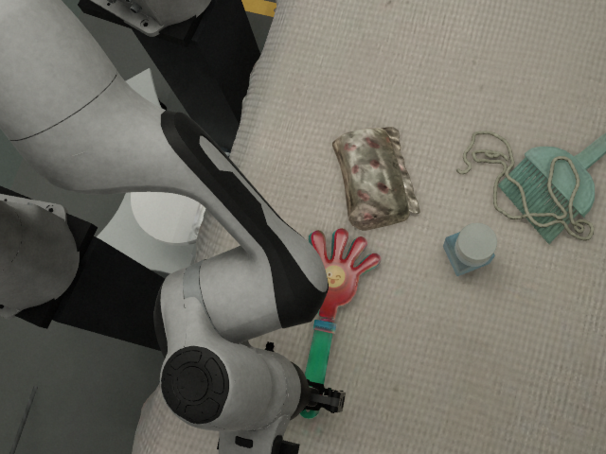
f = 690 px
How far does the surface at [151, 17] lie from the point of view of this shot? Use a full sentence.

Looking through the camera, the surface at [151, 17] is about 1123mm away.

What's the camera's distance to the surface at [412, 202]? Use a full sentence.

The depth of the surface at [412, 202] is 1013mm.

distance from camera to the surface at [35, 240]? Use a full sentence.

The surface at [35, 240] lies at roughly 944mm from the camera.

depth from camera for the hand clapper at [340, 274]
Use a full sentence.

The hand clapper at [340, 274] lies at roughly 988mm from the camera.

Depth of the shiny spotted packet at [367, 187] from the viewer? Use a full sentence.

In camera coordinates, the shiny spotted packet at [367, 187] has a depth of 995mm.

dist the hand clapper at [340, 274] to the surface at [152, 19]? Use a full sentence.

The segment joining the hand clapper at [340, 274] and the surface at [152, 19] has a length of 523mm.

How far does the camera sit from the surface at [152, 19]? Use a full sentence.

The distance from the camera to the surface at [152, 19] comes out to 1125mm.

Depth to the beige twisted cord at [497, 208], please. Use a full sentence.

Relative to the camera, the beige twisted cord at [497, 208] sits at a depth of 997mm.

